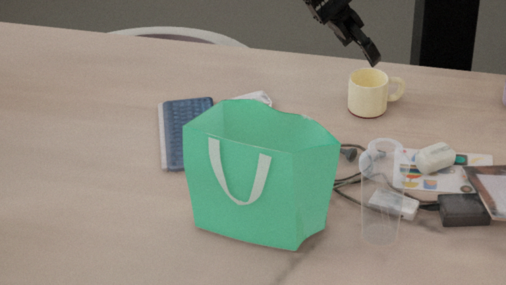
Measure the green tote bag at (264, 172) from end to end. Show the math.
Real size ≈ 29.2 cm
Edge pixels: (183, 156), (332, 186)
Size in the image = sqrt((332 - 183)^2 + (186 - 156)^2) = 152 px
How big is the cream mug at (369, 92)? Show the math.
Real size ≈ 13.7 cm
Edge pixels: (348, 91), (403, 94)
Size in the image = sqrt((403 - 348)^2 + (94 - 91)^2) = 55 px
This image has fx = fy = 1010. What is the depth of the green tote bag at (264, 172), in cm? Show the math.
Depth = focal length * real size / size in the image = 1010 * 29.2 / 152 = 194.0 cm
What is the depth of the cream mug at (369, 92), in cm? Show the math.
Depth = focal length * real size / size in the image = 1010 * 13.7 / 55 = 251.6 cm
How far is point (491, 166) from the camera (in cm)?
220.6
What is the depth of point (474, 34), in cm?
277.9
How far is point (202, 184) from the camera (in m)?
1.979
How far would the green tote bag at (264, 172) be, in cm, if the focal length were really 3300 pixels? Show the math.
Depth = focal length * real size / size in the image = 3300 * 29.2 / 152 = 633.9 cm
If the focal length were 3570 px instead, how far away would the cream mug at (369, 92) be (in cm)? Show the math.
Depth = focal length * real size / size in the image = 3570 * 13.7 / 55 = 889.3 cm
